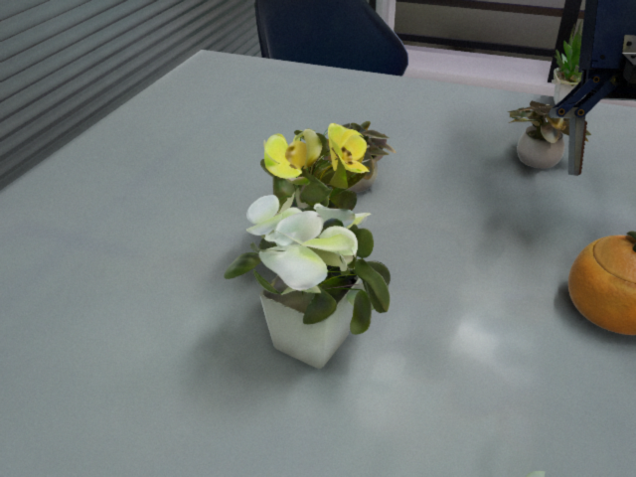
Does the gap between the lens and the yellow flowers @ (297, 182) exceed 100 cm? True or false?
=> False.
Could you estimate how far the orange jar @ (588, 289) is from the camera?
=> The camera sees the orange jar @ (588, 289) at a depth of 57.1 cm.
Checking: how far is the white flowers @ (297, 325) from my camera right now?
=> The white flowers @ (297, 325) is at a depth of 52.4 cm.
Which lies at the greater depth: the surface at (136, 473) or the succulent @ (542, 143)?
=> Of the surface at (136, 473) and the succulent @ (542, 143), the one sitting further away is the succulent @ (542, 143).
How far into the scene is the surface at (490, 104), counting from the camera?
=> Measured from the camera, the surface at (490, 104) is 98.3 cm away.
Is the surface at (384, 167) at a shallower depth than the surface at (625, 110)? True or false?
=> True.
Please report the distance between the lens and the surface at (591, 379).
=> Relative to the camera, the surface at (591, 379) sits at a depth of 54.1 cm.
